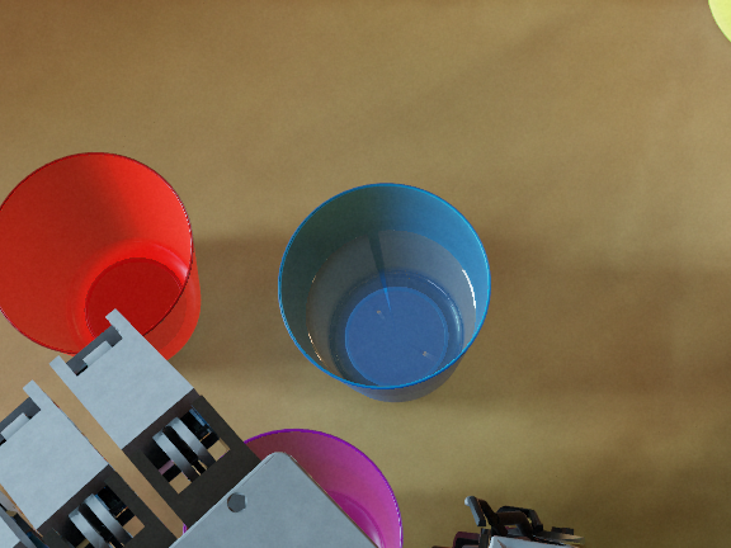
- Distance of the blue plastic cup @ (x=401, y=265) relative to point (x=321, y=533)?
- 223 mm.
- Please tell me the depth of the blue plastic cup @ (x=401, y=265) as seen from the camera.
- 656 mm.
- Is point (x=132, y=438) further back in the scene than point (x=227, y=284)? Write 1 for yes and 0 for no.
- 0
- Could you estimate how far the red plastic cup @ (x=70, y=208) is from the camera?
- 667 mm.
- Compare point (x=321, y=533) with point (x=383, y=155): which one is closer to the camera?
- Point (x=321, y=533).
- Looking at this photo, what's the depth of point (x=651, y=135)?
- 708 mm.
